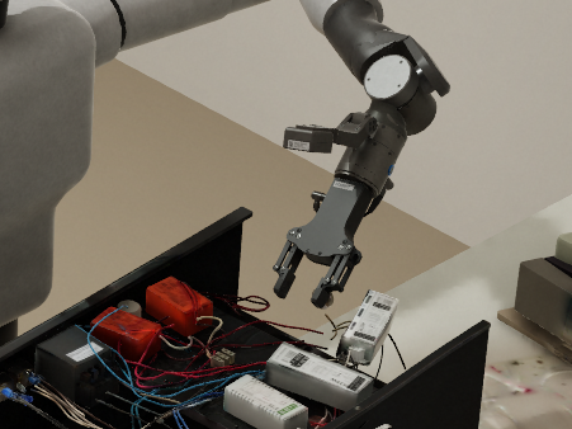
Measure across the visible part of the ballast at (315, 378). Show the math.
Physical size ≈ 4.6 cm
Edge pixels: (308, 398), (324, 358)
Size in pixels = √((324 − 308)² + (398 − 358)²) = 43 px
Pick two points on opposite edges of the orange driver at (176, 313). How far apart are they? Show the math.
Physical size ≈ 7.3 cm
Edge pixels: (152, 284), (193, 333)
Size in pixels = √((193 − 152)² + (333 − 284)²) = 64 px
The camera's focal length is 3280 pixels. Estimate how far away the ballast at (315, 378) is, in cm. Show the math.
Distance = focal length × physical size / size in pixels = 3280 × 4.6 / 43 = 350.9 cm
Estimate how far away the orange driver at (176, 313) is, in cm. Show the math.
Distance = focal length × physical size / size in pixels = 3280 × 7.3 / 64 = 374.1 cm
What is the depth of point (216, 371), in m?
3.52
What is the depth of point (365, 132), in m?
3.66
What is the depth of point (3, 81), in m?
3.58
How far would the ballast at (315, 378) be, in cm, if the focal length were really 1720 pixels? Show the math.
Distance = focal length × physical size / size in pixels = 1720 × 4.6 / 43 = 184.0 cm
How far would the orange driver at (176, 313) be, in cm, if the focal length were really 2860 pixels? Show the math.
Distance = focal length × physical size / size in pixels = 2860 × 7.3 / 64 = 326.2 cm
